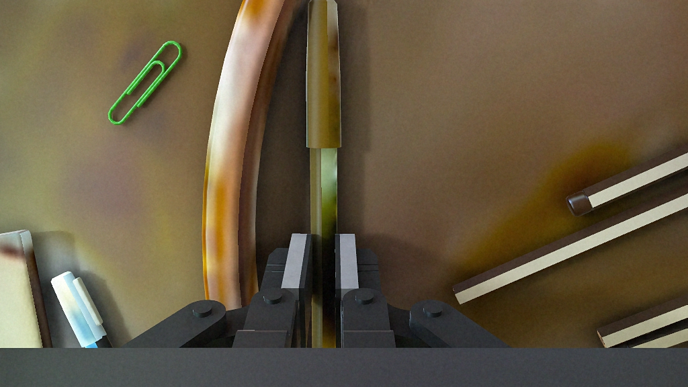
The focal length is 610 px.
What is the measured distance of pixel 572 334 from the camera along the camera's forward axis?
211mm

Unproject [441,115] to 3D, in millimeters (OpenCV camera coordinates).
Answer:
(33, -26, 206)

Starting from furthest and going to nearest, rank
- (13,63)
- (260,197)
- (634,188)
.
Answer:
(13,63)
(260,197)
(634,188)

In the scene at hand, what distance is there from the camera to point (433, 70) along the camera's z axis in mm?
204

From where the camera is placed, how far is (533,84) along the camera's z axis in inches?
7.90

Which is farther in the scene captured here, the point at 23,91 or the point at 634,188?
the point at 23,91

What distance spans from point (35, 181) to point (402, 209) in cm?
15.1

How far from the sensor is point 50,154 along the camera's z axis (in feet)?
0.810

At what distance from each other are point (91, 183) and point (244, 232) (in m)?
0.081

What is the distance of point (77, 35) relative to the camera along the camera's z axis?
0.781 feet

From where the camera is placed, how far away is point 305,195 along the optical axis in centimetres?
21.6

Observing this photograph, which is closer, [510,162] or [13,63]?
[510,162]

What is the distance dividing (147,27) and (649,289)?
0.667 ft

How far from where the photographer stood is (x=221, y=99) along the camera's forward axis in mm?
195

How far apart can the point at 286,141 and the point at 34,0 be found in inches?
4.62

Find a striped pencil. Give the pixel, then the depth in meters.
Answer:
(673,159), 0.191 meters

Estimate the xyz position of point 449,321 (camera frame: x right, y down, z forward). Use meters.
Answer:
(0.027, 0.033, 0.159)

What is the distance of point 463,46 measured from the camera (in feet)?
0.662

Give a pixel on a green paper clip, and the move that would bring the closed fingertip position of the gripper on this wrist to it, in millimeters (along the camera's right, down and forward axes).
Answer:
(146, 95), offset (-69, -63, 29)
